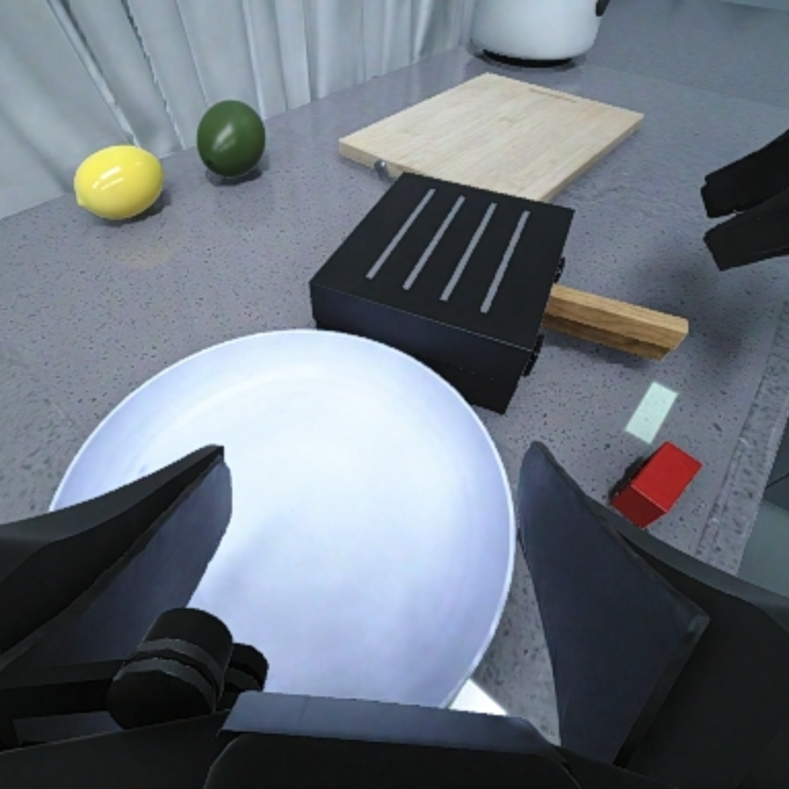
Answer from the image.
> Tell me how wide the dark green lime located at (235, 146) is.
About 69 millimetres
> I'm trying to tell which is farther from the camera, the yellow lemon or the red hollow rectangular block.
The yellow lemon
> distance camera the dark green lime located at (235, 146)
About 417 millimetres
